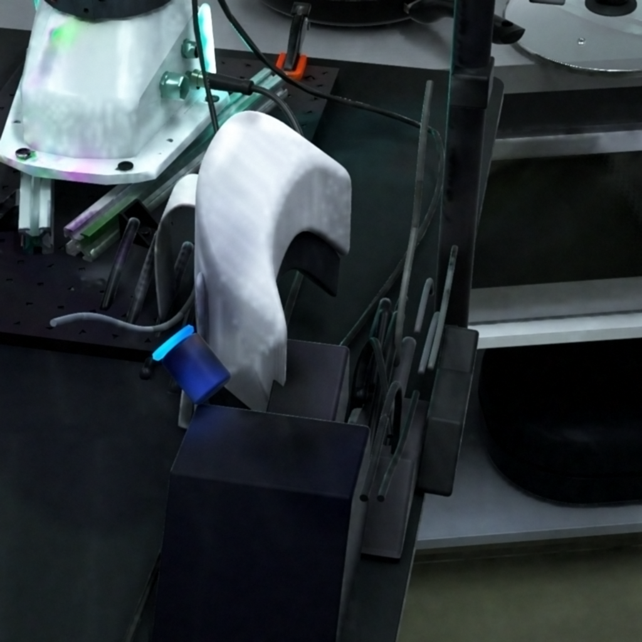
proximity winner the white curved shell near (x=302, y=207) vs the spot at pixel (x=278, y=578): spot at pixel (x=278, y=578)
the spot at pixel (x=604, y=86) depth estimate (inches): 68.3
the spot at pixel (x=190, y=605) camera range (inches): 34.9
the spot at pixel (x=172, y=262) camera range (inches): 44.9
